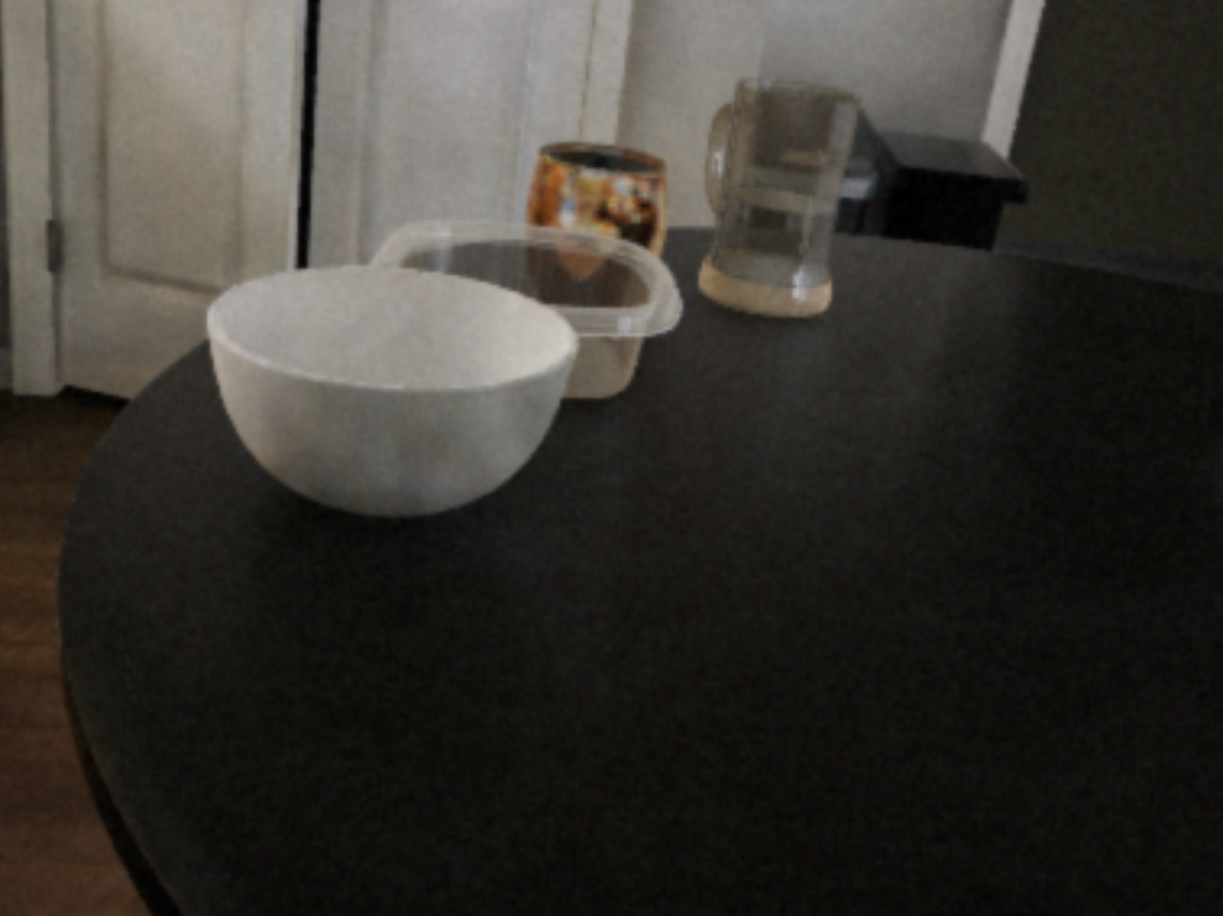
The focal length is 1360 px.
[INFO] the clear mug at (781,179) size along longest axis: 7 inches
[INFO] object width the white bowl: 6 inches
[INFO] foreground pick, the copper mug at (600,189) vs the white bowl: The white bowl
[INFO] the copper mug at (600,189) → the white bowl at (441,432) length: 14 inches
